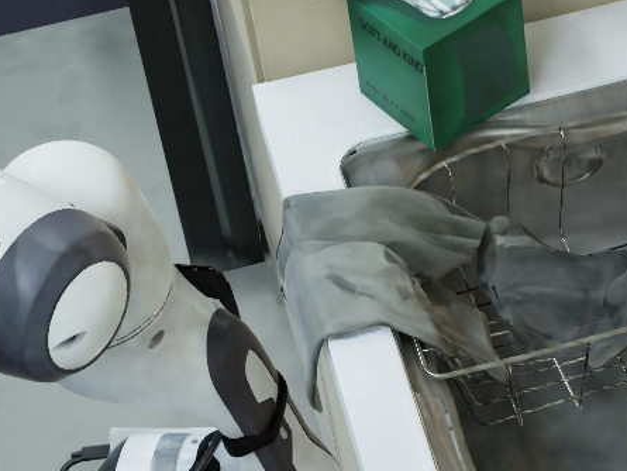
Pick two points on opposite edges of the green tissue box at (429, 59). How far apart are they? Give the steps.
True size ~ 17.0 cm
Opposite edges: (358, 78), (525, 36)
Size in pixels = sqrt((525 - 358)**2 + (78 - 36)**2) = 172 px
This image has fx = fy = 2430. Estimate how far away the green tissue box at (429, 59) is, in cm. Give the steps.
Distance = focal length * true size / size in pixels = 2430 * 17.0 / 172 = 240.2 cm
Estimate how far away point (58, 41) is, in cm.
390.6
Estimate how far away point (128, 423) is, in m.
3.24
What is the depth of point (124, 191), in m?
1.51
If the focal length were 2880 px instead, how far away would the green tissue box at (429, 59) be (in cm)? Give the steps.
Distance = focal length * true size / size in pixels = 2880 * 17.0 / 172 = 284.7 cm
